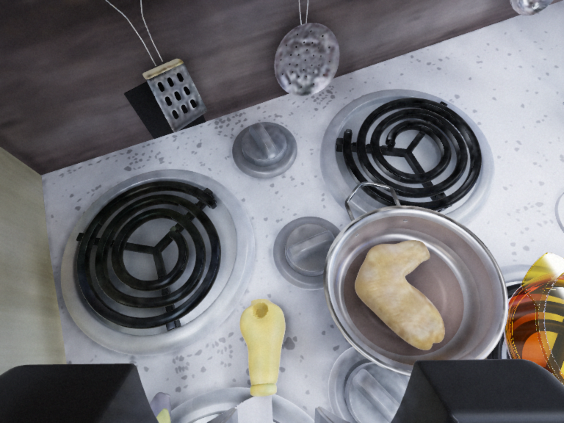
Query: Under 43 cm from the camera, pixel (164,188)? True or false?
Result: True.
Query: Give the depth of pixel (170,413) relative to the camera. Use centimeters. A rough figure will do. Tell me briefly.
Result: From the lens, pixel (170,413) is about 17 cm away.
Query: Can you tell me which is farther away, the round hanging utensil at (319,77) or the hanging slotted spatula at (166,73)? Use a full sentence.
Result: Ranking the round hanging utensil at (319,77) and the hanging slotted spatula at (166,73) by depth, the farther comes out as the round hanging utensil.
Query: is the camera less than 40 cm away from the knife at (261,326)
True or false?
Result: True.
